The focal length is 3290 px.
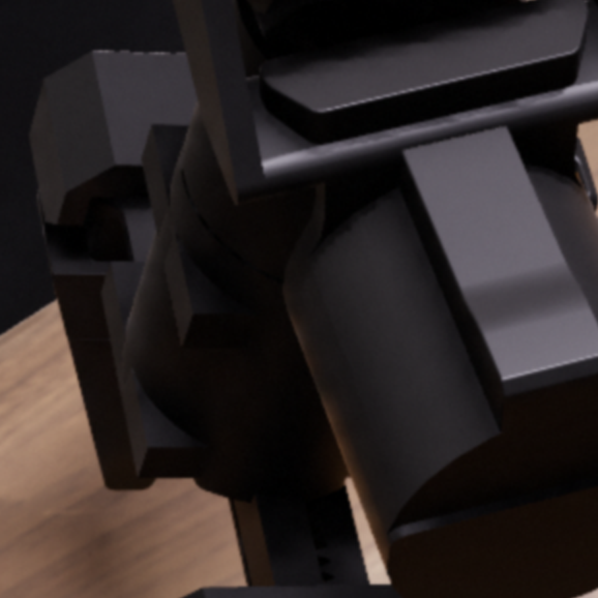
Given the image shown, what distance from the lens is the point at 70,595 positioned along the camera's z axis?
2.685 ft

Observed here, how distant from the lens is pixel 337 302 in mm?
558

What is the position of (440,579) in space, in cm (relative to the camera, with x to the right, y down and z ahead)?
(2.4, 4.7, 55.4)

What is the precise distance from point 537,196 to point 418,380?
0.036m

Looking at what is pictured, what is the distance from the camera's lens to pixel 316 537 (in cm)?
66.1

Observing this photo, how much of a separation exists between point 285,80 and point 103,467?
0.748 feet

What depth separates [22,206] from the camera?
1319 millimetres

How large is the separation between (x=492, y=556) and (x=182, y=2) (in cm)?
10.7

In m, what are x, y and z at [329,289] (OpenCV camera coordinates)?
(0.005, -0.002, 0.560)

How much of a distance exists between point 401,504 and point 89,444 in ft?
1.025

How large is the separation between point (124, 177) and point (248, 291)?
0.093m

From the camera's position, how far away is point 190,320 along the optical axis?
2.017 ft

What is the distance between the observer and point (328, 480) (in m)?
0.659

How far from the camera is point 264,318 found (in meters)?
0.618

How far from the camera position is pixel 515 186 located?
546 millimetres

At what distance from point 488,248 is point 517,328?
0.060 ft

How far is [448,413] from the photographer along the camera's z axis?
1.752 feet

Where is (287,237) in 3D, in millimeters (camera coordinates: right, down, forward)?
(-2, -11, 602)
